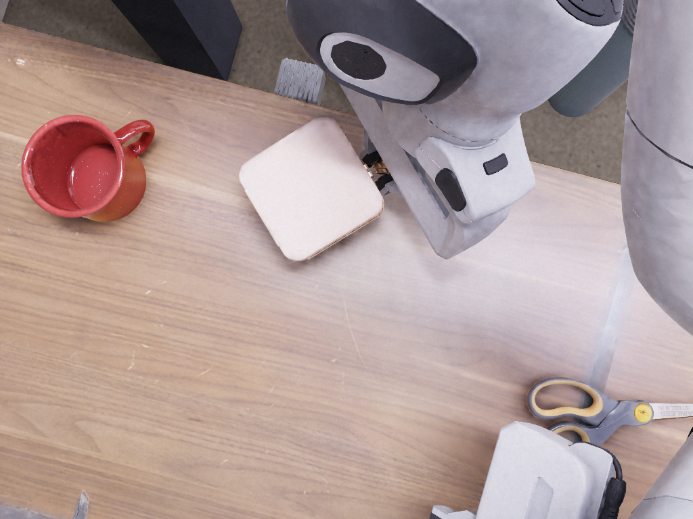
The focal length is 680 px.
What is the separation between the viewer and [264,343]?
0.664m

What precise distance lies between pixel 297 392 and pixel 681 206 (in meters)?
0.528

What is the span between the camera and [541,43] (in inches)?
13.95

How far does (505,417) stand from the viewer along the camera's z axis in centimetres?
65.1

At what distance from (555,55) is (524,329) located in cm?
35.0

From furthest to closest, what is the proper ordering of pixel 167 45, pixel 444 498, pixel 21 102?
pixel 167 45 → pixel 21 102 → pixel 444 498

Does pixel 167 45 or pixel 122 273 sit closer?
pixel 122 273

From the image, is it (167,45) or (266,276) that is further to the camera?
(167,45)

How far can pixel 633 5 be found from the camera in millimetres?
1039

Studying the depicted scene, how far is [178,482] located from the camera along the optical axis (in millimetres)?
658

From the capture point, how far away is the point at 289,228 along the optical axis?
0.582 meters

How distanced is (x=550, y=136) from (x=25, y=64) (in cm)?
116.8

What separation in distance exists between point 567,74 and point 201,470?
49.3cm

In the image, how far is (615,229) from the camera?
2.164 feet

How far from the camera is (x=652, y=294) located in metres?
0.202

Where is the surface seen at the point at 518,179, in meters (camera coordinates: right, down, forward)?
(0.123, -0.057, 0.484)

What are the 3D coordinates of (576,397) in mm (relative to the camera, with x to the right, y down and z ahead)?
(221, 133, 650)
